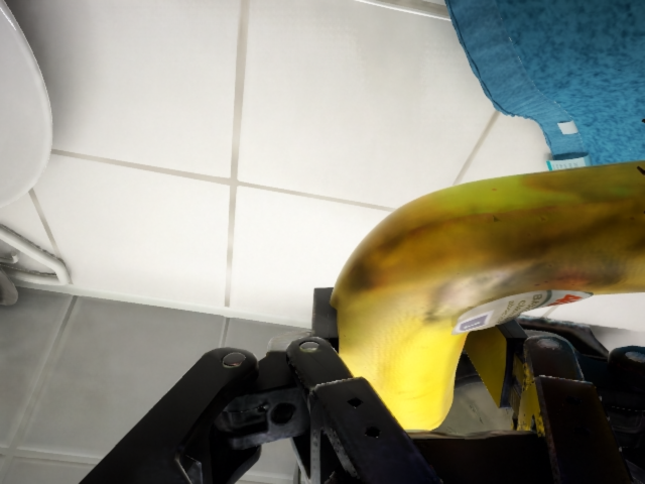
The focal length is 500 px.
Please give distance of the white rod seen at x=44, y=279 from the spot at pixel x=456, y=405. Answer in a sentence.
As the crow flies, the white rod seen at x=44, y=279 to the spot at pixel x=456, y=405 is 11.4 in.
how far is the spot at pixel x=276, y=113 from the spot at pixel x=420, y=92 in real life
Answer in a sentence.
The distance of the spot at pixel x=420, y=92 from the spot at pixel x=276, y=113 is about 2.5 in.
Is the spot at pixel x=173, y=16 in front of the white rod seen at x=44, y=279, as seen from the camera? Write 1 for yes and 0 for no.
1
